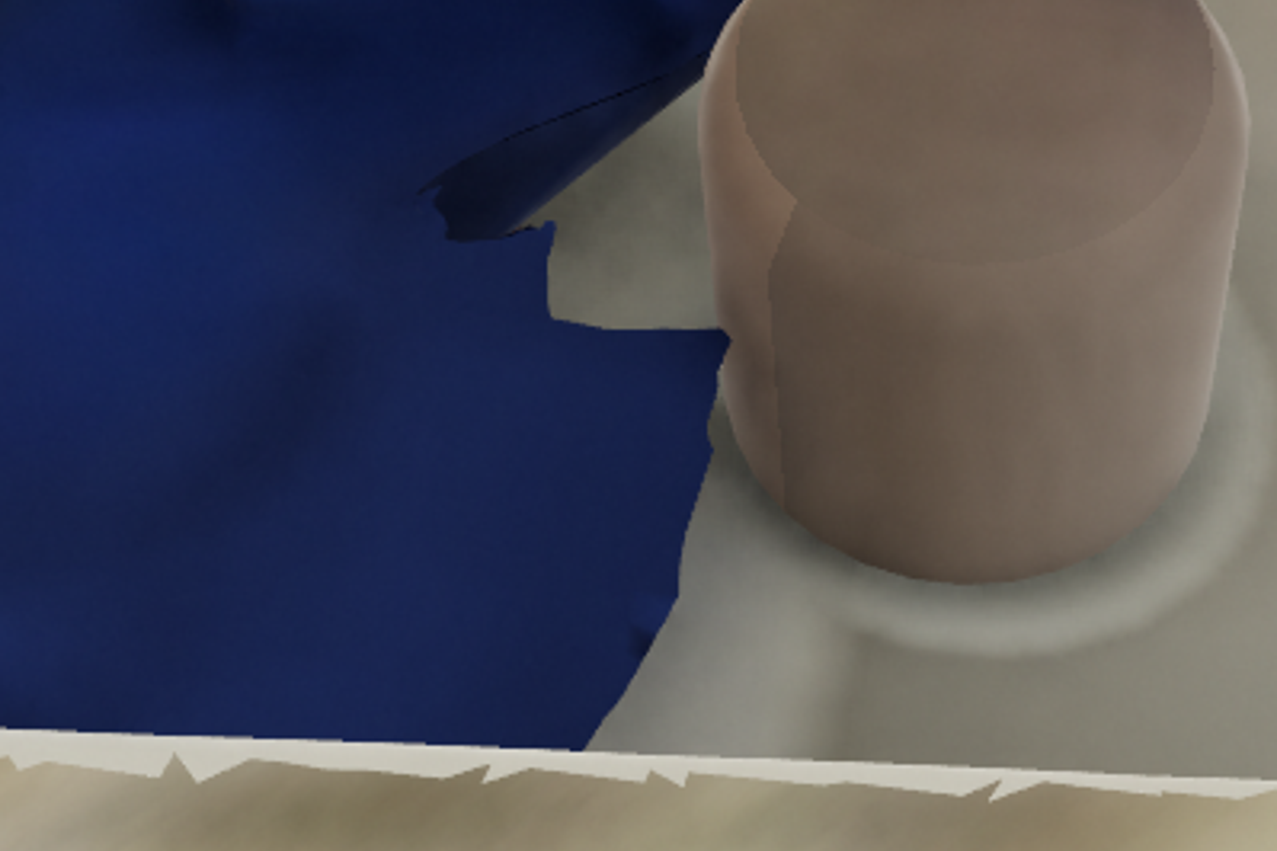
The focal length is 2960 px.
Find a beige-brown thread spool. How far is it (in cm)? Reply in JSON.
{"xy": [910, 407], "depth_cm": 34.7}
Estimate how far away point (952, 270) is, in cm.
33.0
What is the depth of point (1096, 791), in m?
0.152
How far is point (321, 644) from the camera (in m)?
0.338
